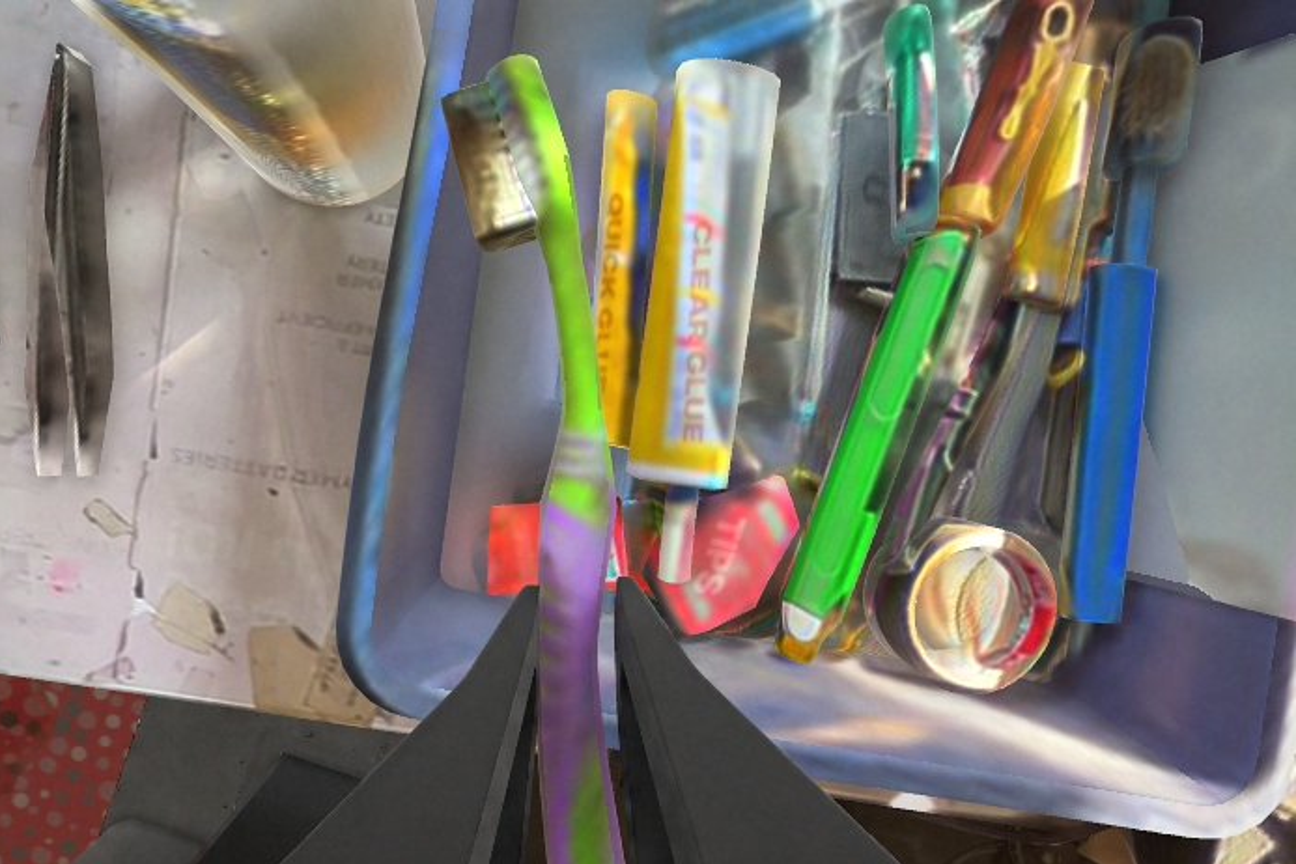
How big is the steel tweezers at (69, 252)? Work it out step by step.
True size ≈ 12.3 cm
Opposite edges: (69, 47), (69, 416)
Apparent size = 416 − 47 = 369 px
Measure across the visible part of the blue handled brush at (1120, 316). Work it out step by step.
True size ≈ 19.0 cm
Opposite edges: (1078, 621), (1163, 19)
Apparent size = √((1163 − 1078)² + (621 − 19)²) = 608 px
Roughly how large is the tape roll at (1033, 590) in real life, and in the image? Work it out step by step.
True size ≈ 5.5 cm
Opposite edges: (935, 685), (981, 524)
Apparent size = √((981 − 935)² + (685 − 524)²) = 167 px
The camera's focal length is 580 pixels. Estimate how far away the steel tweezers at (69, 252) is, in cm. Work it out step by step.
Depth = focal length × true size ÷ apparent size = 580 × 12.3 ÷ 369 = 19.3 cm
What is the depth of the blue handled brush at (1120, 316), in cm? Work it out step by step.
Depth = focal length × true size ÷ apparent size = 580 × 19.0 ÷ 608 = 18.1 cm
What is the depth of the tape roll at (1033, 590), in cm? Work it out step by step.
Depth = focal length × true size ÷ apparent size = 580 × 5.5 ÷ 167 = 19.1 cm
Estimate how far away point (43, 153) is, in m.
0.195
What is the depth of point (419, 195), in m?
0.142
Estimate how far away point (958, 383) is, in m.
0.203
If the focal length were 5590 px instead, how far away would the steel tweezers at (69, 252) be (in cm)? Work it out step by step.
Depth = focal length × true size ÷ apparent size = 5590 × 12.3 ÷ 369 = 186.3 cm
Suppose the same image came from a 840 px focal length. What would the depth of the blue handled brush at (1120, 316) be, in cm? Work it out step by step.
Depth = focal length × true size ÷ apparent size = 840 × 19.0 ÷ 608 = 26.2 cm
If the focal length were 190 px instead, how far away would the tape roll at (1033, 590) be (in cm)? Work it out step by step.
Depth = focal length × true size ÷ apparent size = 190 × 5.5 ÷ 167 = 6.3 cm
